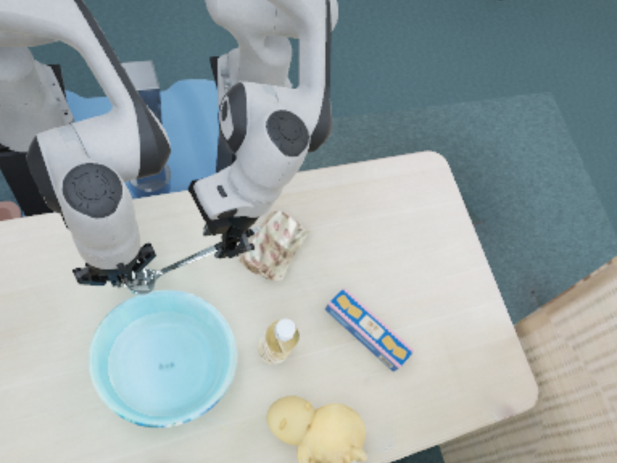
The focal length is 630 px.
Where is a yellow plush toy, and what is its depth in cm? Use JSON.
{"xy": [324, 431], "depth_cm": 121.8}
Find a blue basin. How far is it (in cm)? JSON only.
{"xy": [132, 368], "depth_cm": 122.8}
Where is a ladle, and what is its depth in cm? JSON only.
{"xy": [139, 281], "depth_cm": 114.5}
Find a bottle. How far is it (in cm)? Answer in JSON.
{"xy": [281, 350], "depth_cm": 123.0}
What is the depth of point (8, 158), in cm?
134.2
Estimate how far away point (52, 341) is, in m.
1.230
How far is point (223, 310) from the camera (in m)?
1.352
